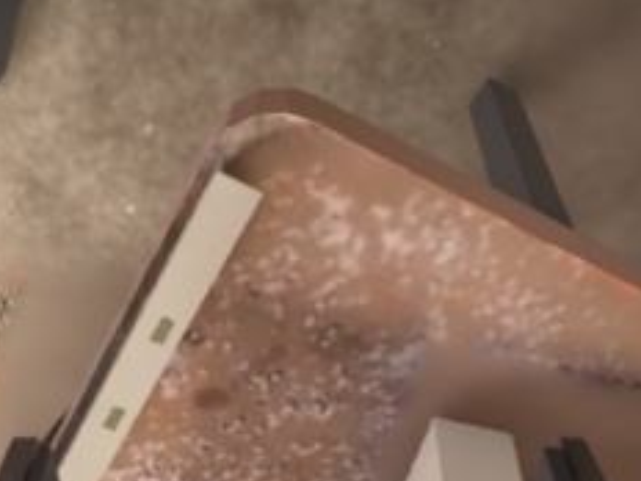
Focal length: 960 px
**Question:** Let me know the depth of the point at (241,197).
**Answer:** Approx. 246 millimetres.

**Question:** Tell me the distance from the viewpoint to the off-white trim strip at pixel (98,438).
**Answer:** Approx. 287 millimetres.

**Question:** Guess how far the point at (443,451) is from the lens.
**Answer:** Approx. 277 millimetres.

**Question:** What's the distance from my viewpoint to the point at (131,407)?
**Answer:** Approx. 281 millimetres.

